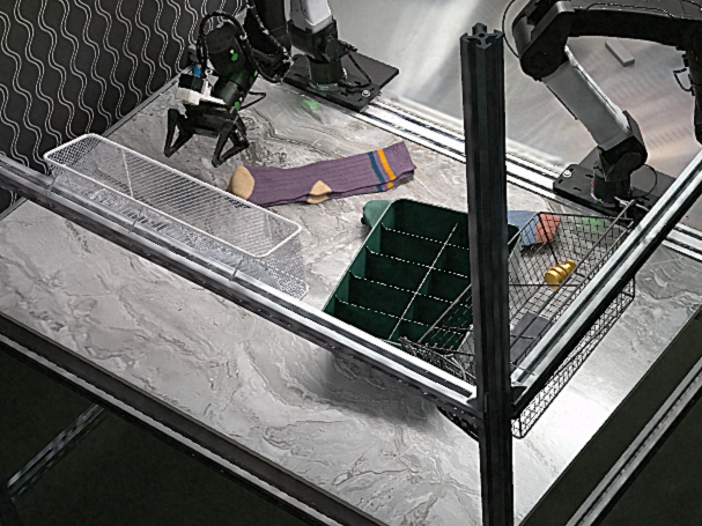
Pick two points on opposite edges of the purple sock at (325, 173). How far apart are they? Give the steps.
Physical span ≈ 32.1 cm
Endpoints: (229, 188), (411, 161)
Span in pixels = √((411 - 229)² + (188 - 161)²) = 184 px
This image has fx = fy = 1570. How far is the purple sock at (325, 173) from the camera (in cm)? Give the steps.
Depth = focal length × physical span / span in pixels = 1570 × 32.1 / 184 = 273.9 cm
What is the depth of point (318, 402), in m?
2.390
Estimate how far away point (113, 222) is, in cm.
210.1
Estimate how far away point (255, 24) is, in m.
2.687
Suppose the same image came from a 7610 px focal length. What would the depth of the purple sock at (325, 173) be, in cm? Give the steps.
Depth = focal length × physical span / span in pixels = 7610 × 32.1 / 184 = 1327.6 cm
